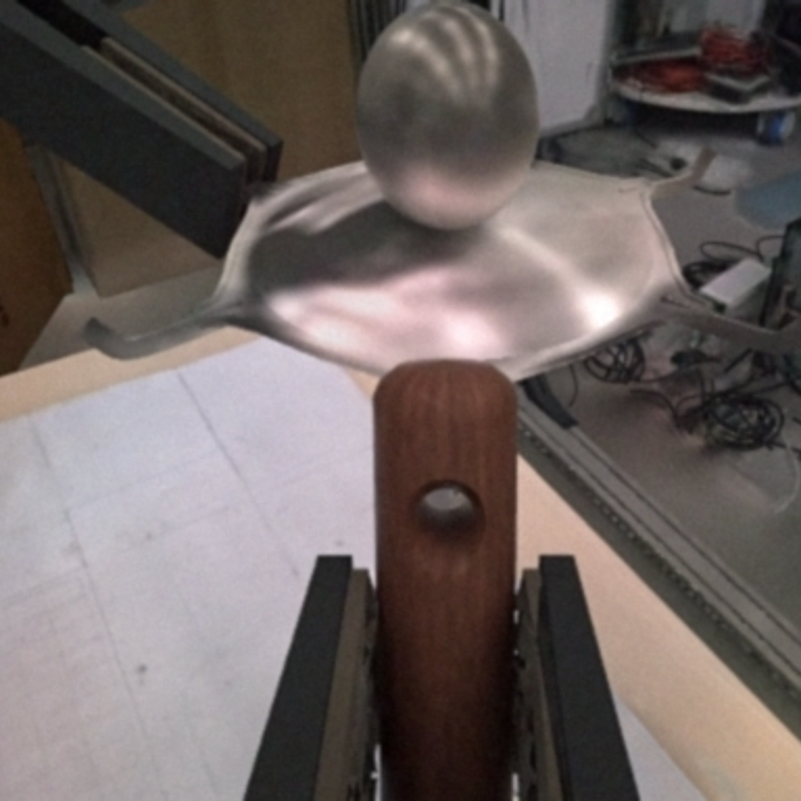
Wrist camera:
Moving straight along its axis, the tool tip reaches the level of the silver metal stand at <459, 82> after 6.1 cm.
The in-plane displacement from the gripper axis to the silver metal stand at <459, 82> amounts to 0.2 cm right and 5.5 cm up.
